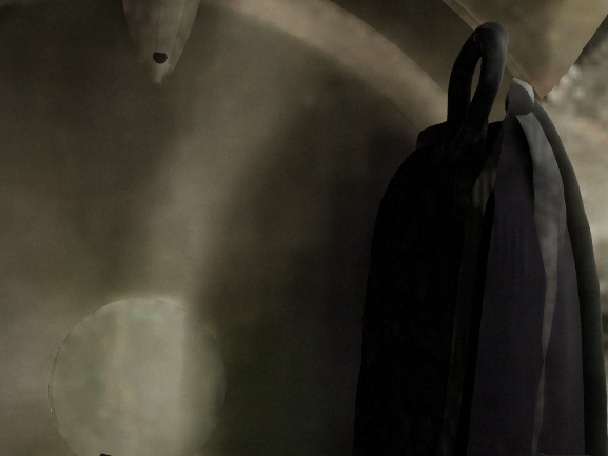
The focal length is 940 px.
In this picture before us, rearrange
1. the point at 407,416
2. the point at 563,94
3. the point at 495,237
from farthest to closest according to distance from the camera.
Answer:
the point at 563,94, the point at 407,416, the point at 495,237

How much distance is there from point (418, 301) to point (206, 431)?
20.8 centimetres

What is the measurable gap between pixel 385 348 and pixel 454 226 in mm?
38

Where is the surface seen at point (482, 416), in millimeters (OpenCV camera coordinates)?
(37, 39, 193)

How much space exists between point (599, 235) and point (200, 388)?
0.23 m

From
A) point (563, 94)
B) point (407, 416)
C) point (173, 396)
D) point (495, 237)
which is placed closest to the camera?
point (495, 237)

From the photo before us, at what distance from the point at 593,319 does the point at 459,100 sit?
0.203 feet

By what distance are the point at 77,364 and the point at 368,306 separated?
0.19m

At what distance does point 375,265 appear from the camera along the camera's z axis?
0.26 m

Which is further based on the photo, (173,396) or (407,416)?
(173,396)

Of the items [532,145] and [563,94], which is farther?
[563,94]

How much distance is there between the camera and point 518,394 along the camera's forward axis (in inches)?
7.61

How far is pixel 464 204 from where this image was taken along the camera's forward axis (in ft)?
0.77

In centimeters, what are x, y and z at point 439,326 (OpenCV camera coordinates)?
(3.5, 2.5, 23.9)

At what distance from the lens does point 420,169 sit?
247mm

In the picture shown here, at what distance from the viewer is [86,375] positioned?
413mm

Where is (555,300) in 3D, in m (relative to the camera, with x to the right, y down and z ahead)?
(0.054, 0.016, 0.201)

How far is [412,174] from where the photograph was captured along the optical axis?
25.0cm

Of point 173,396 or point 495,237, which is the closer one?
point 495,237

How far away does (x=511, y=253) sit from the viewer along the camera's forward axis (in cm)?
19.6

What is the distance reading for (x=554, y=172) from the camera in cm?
20.1

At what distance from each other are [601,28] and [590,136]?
0.04 metres

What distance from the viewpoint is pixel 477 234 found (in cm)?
20.0
